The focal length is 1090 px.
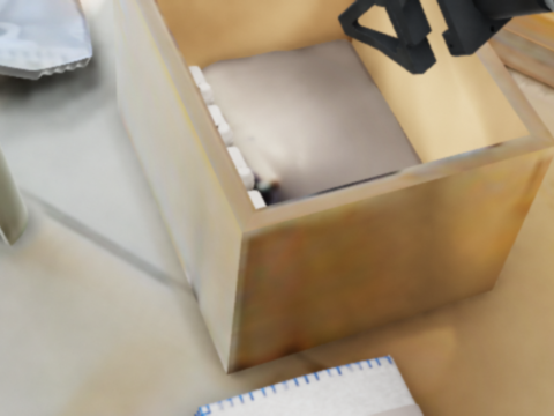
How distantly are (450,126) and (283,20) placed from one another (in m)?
0.20

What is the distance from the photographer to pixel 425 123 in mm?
965

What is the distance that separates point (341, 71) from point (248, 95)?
0.10m

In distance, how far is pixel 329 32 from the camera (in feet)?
3.45

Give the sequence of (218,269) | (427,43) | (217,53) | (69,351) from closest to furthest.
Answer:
1. (427,43)
2. (218,269)
3. (69,351)
4. (217,53)

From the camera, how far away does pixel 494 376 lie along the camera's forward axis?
2.984 ft

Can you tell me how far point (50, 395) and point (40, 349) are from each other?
4.3 cm

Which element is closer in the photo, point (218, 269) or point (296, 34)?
point (218, 269)

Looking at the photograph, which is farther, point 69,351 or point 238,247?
point 69,351

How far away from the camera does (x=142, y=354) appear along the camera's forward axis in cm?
89.4

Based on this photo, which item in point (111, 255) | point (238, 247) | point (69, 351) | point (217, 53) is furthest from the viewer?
point (217, 53)

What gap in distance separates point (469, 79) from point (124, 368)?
363 millimetres

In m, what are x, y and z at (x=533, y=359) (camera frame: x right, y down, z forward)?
(0.219, 0.129, 0.922)

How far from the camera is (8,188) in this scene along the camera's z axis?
2.975 ft

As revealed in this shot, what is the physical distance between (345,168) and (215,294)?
0.18 meters

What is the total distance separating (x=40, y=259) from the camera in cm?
94.0

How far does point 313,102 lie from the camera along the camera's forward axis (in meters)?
0.99

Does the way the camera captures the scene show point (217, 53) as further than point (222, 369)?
Yes

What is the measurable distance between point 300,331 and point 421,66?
0.891ft

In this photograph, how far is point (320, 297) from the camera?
844 mm

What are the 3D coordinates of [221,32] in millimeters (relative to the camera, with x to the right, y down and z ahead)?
(-51, -159, 993)

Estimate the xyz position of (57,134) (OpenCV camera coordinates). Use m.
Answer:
(-0.205, -0.069, 1.023)

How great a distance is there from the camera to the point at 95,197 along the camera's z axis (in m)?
0.98
